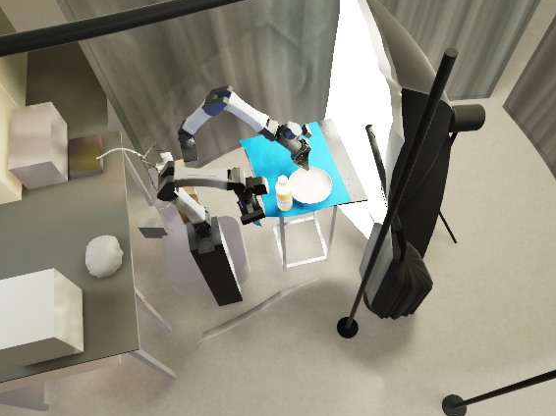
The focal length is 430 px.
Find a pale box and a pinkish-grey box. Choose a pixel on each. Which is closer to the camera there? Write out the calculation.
Pale box: pixel (41, 322), depth: about 150.0 cm
Pinkish-grey box: pixel (37, 124), depth: about 200.3 cm
Comparison: 150.0 < 200.3
Closer: pale box
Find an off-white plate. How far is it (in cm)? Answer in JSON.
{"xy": [302, 185], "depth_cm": 192.8}
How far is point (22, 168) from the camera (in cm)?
190.3
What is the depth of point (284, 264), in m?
2.46
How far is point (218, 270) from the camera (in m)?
2.04
